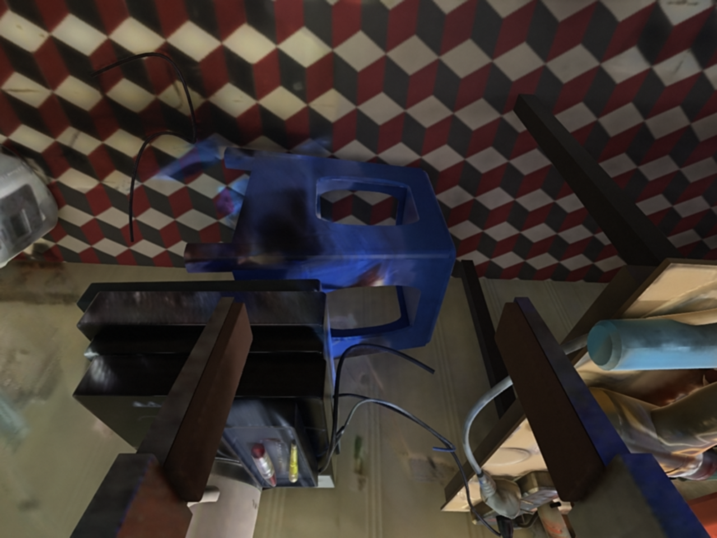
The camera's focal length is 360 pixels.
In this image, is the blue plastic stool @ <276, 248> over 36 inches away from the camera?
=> no
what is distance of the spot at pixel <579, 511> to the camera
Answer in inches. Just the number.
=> 2.9
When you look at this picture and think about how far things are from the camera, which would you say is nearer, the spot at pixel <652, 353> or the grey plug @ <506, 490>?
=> spot at pixel <652, 353>
